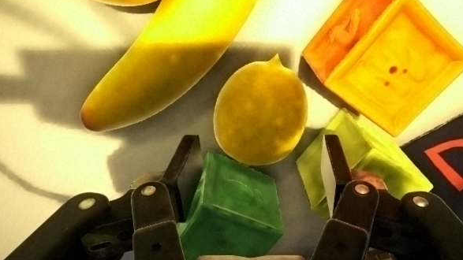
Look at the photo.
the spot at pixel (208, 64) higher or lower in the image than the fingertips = higher
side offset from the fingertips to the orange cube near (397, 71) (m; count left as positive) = -0.065
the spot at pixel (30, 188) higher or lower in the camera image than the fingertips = lower
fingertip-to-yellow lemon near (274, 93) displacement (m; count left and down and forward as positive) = [-0.006, -0.026, 0.006]
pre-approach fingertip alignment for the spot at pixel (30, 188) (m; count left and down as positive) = [0.161, 0.055]
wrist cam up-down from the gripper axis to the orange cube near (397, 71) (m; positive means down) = -0.036
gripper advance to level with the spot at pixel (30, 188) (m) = 0.030
